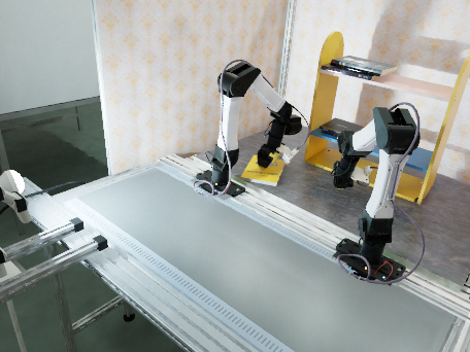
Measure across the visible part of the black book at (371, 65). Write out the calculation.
True size ≈ 22.3 cm
Edge pixels: (336, 58), (392, 70)
Size in pixels = √((392 - 336)² + (70 - 58)²) = 57 px
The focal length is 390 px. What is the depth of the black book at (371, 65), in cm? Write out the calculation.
Depth = focal length · true size / size in pixels = 390 · 22.3 / 57 = 152.6 cm
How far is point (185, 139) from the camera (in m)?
1.666
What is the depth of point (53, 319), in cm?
176.7
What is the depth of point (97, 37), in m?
1.214
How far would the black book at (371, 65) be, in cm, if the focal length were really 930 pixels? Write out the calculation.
Depth = focal length · true size / size in pixels = 930 · 22.3 / 57 = 363.8 cm
